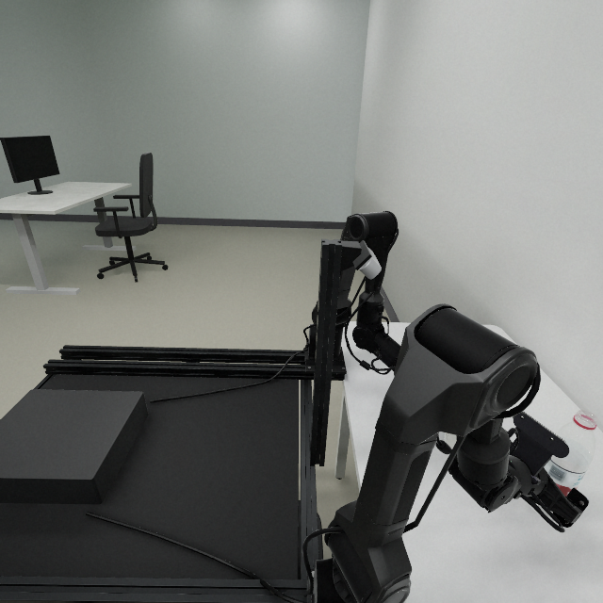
Prompt: Camera-to-pixel (463, 503) range? [inches] Format: JSON
Response: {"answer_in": 26.8}

Prompt: Compute the depth of the thin black cable at pixel (195, 549) in camera coordinates. [inches] Format: JSON
Response: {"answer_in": 23.1}

Prompt: How far into the scene is pixel (534, 558), counting from the camera? [inches] Format: JSON
Response: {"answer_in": 23.5}

Prompt: Estimate depth: pixel (464, 293). [inches] Format: JSON
Response: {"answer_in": 64.1}

Prompt: Compute the norm of the vector from pixel (463, 503) to pixel (476, 74). [inches] Format: JSON
Response: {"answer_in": 66.8}

Prompt: Taking depth into account, what's the distance between pixel (56, 362) and the thin black cable at pixel (195, 549)? [inches] Format: JSON
Response: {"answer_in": 27.4}

